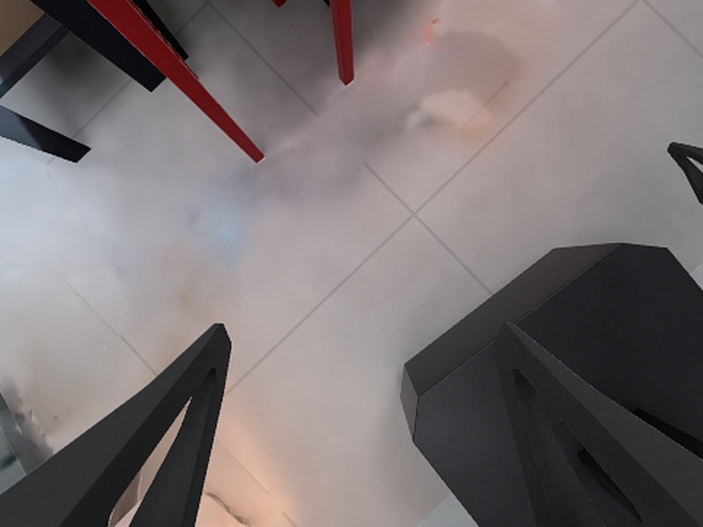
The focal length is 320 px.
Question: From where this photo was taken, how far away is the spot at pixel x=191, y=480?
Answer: 9.4 cm

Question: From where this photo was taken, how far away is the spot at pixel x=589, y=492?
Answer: 60.8 cm

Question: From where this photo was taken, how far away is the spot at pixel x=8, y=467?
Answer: 81.8 cm

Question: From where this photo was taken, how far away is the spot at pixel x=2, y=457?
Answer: 81.9 cm

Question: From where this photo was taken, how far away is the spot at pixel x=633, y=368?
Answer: 60.6 cm

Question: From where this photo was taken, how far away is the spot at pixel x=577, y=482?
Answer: 9.5 cm

